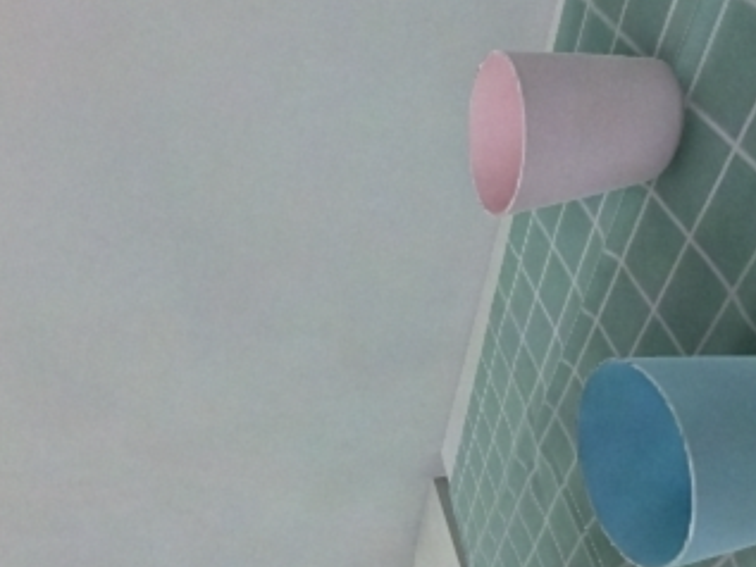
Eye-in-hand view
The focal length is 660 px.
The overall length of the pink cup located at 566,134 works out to ten centimetres.
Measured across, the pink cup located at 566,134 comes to six centimetres.
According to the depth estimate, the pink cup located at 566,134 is twenty-nine centimetres from the camera.
